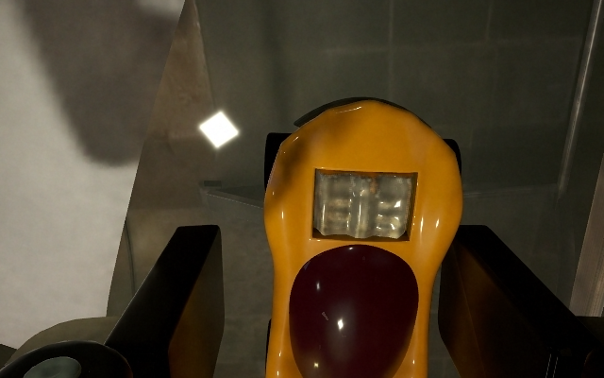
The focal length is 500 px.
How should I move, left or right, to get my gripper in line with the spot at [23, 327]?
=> left
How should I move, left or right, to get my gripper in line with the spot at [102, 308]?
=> left
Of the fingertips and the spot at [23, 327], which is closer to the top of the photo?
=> the fingertips
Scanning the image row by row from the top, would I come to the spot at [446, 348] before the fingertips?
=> no
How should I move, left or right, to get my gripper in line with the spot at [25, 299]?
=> left
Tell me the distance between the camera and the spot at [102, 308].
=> about 4.1 in
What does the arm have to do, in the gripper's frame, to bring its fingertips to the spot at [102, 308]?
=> 1.8 in left / 0.5 in down / 0.3 in forward
